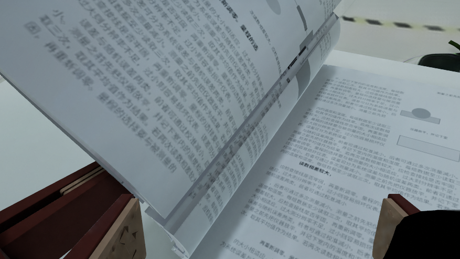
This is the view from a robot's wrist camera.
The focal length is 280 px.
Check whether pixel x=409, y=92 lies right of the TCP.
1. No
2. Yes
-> 2
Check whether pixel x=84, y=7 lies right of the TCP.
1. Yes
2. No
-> 2
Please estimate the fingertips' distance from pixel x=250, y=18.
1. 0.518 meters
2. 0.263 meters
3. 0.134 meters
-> 3
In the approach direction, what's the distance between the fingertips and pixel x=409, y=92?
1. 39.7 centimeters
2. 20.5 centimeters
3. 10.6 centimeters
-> 2
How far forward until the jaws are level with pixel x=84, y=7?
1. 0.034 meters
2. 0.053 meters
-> 2
